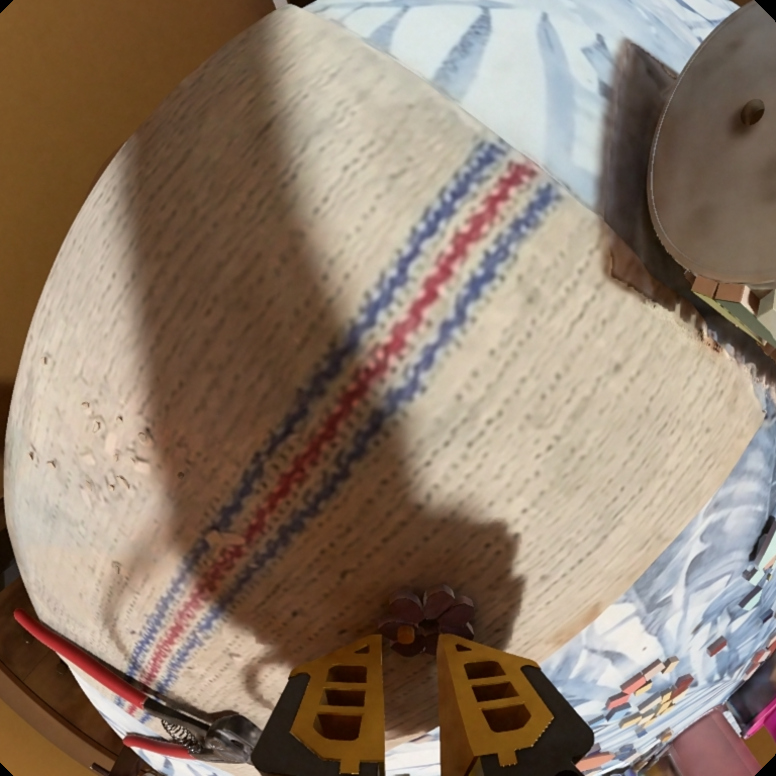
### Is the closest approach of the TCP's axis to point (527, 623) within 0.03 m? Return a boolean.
False

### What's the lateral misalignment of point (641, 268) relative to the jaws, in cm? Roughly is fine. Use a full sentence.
Lining my fingers up with point (641, 268) takes a sideways move of 8 cm right.

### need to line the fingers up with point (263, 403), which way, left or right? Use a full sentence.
With respect to the fingers, point (263, 403) is located on the left.

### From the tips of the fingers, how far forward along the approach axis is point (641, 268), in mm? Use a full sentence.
Measured along the approach axis, the fingertips are short of point (641, 268) by 15 mm.

